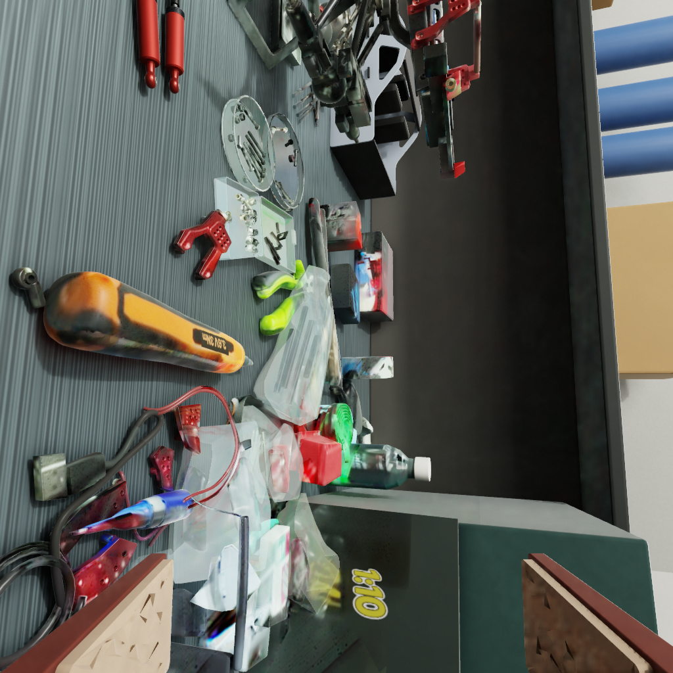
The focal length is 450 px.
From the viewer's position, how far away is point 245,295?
375 mm

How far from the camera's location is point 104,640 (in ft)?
0.226

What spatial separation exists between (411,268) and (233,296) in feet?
1.672

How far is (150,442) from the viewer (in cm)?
26.1

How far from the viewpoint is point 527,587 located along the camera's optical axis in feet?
0.310

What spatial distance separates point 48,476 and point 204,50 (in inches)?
11.80

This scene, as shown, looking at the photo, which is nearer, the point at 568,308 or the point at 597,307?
the point at 597,307

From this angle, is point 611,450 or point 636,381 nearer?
point 611,450

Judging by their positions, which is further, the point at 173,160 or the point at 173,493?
the point at 173,160

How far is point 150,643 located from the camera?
86 mm

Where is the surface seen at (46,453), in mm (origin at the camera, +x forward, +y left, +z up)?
(198, 127, -52)

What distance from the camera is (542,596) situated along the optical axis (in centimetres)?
8.7

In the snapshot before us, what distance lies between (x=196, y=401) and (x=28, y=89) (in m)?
0.191

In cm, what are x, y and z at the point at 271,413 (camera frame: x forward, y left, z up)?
(40.4, 5.9, -6.9)

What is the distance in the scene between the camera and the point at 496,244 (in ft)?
2.531

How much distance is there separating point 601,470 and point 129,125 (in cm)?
62.4

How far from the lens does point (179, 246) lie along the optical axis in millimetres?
280
